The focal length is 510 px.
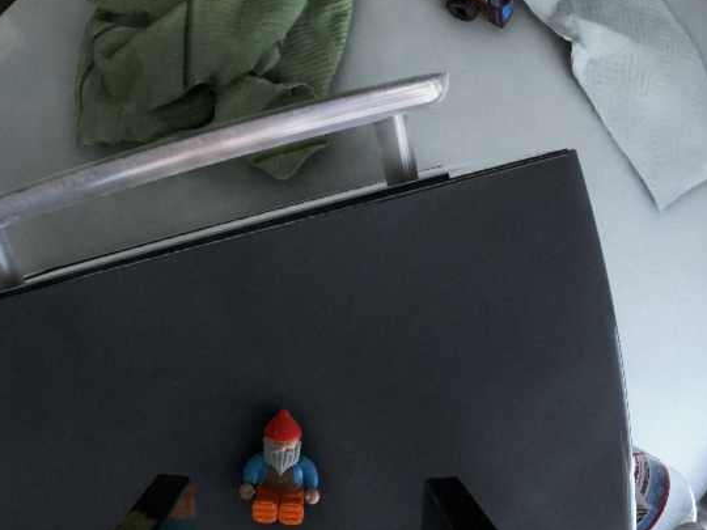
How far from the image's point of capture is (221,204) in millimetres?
355

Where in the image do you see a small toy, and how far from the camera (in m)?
(293, 467), 0.152 m

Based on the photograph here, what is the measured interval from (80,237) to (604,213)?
0.413 metres

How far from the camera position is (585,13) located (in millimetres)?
365

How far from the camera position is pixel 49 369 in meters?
0.153

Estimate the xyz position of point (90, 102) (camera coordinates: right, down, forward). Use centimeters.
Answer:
(-18.2, -11.1, 30.6)

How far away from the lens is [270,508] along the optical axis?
0.144m

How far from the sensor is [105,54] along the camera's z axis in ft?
0.949

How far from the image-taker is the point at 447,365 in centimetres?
16.3

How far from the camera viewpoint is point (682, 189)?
14.82 inches

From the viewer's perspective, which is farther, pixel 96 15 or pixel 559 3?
pixel 559 3

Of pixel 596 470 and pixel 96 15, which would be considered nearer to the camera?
pixel 596 470

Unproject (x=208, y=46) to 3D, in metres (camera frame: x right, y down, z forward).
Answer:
(-0.089, -0.135, 0.284)

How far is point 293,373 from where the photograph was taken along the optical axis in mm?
159

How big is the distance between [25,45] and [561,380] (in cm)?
45.3

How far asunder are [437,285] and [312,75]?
0.785ft

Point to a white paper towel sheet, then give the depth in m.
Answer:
(657, 68), 0.373 m

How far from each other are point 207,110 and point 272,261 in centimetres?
20.1

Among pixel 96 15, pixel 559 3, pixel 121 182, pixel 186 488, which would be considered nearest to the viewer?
pixel 186 488
